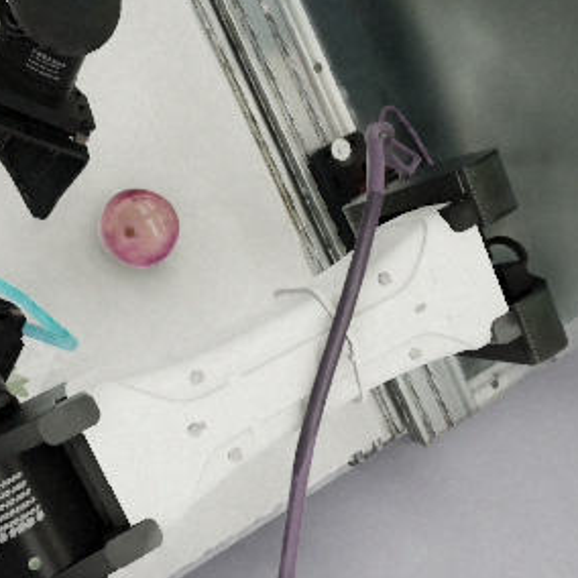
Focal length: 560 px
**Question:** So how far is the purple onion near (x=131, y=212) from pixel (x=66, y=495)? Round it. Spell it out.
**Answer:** Fifteen inches

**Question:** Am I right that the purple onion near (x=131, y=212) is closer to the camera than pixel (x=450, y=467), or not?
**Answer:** Yes

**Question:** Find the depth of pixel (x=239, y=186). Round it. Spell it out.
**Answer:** Twenty-six inches

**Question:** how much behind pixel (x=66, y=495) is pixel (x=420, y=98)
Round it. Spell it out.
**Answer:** Twenty-two inches

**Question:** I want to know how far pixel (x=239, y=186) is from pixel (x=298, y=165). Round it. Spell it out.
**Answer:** Three inches

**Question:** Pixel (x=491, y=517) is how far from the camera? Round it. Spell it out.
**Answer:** Twenty-three inches

